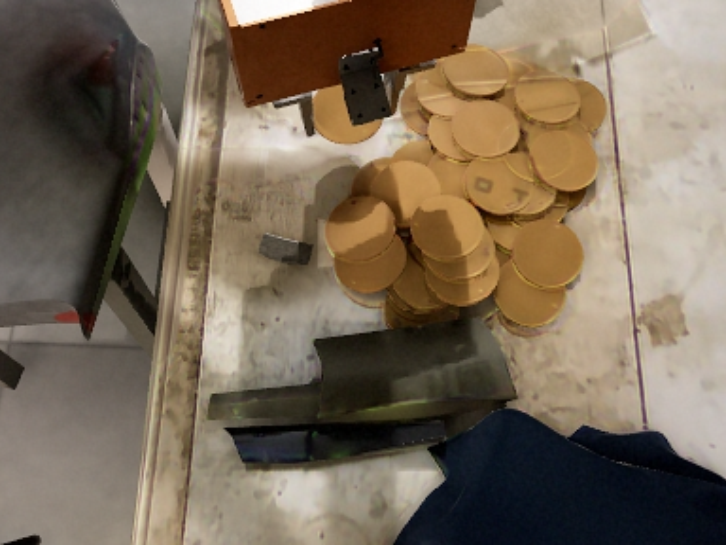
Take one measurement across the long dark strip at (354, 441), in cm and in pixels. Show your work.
Physical span: about 14.8 cm
Opposite edges: (234, 445), (444, 439)
Span in pixels = sqrt((444 - 234)^2 + (445 - 439)^2) = 210 px
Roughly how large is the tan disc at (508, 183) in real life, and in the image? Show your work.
Physical span: about 5.7 cm
Opposite edges: (465, 189), (534, 180)
Span in pixels = sqrt((534 - 465)^2 + (189 - 180)^2) = 70 px
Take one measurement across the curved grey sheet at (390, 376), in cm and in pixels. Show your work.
Physical span: about 21.8 cm
Opposite edges: (209, 402), (506, 361)
Span in pixels = sqrt((506 - 209)^2 + (402 - 361)^2) = 300 px
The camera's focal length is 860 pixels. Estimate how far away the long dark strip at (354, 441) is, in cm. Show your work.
Distance = focal length * physical span / span in pixels = 860 * 14.8 / 210 = 60.6 cm
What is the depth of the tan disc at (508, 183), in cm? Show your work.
Distance = focal length * physical span / span in pixels = 860 * 5.7 / 70 = 70.0 cm
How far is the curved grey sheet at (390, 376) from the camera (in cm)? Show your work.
Distance = focal length * physical span / span in pixels = 860 * 21.8 / 300 = 62.5 cm
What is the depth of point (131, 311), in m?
1.032
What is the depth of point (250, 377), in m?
0.635
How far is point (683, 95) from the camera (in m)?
0.734
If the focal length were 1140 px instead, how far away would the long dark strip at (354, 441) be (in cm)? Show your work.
Distance = focal length * physical span / span in pixels = 1140 * 14.8 / 210 = 80.3 cm
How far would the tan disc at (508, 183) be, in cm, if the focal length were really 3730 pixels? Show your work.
Distance = focal length * physical span / span in pixels = 3730 * 5.7 / 70 = 303.7 cm
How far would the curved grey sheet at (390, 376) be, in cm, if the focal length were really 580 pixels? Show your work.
Distance = focal length * physical span / span in pixels = 580 * 21.8 / 300 = 42.1 cm
